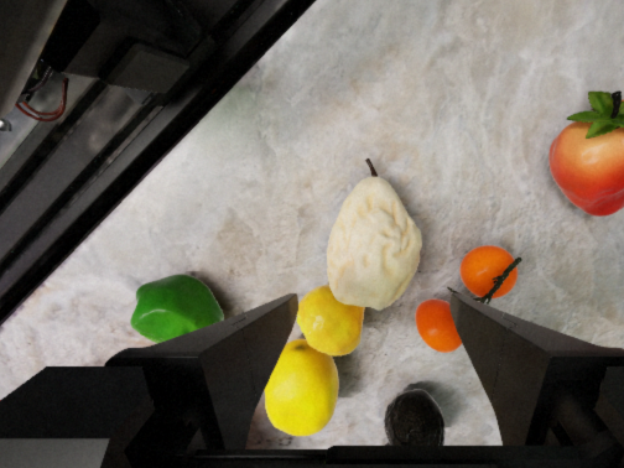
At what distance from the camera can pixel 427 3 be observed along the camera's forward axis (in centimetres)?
15.7

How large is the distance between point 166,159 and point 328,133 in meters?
0.125

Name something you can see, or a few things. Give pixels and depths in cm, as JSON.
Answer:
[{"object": "red orange fruit", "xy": [599, 173], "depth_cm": 12.3}, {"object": "small orange fruits", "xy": [492, 270], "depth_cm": 17.7}, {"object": "pale pear", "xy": [377, 221], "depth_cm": 16.7}]

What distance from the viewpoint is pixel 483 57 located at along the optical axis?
15.7 cm

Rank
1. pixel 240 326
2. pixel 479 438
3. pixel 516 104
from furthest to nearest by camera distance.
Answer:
pixel 479 438
pixel 516 104
pixel 240 326

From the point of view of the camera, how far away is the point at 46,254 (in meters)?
0.299

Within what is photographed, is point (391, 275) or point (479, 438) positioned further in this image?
point (479, 438)

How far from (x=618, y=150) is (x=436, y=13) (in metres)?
0.137

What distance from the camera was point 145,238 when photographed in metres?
0.271

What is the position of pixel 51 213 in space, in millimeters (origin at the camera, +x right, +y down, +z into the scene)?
(-200, -17, 288)

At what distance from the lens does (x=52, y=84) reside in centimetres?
23.6

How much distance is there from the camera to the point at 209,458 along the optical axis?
0.088 meters

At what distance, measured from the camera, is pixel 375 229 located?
0.537 ft

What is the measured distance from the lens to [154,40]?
16.4 centimetres

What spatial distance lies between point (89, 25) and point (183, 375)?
14.7cm

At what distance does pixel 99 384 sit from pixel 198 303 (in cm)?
16.8

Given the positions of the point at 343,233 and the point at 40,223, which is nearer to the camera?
the point at 343,233

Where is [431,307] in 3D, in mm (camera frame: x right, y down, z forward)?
(102, 60, 205)
